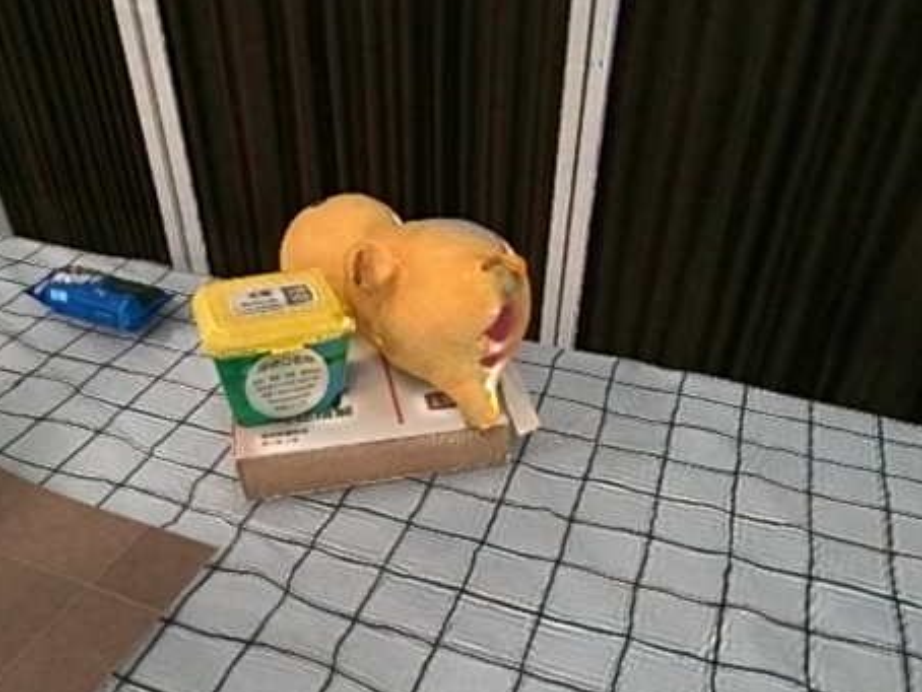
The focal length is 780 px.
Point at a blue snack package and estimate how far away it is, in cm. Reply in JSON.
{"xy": [133, 303], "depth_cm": 63.0}
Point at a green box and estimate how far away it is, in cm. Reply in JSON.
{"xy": [267, 374], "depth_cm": 46.8}
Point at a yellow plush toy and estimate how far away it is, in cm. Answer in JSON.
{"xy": [455, 341], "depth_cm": 46.7}
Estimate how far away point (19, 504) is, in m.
0.484
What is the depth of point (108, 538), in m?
0.466
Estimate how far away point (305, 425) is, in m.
0.500
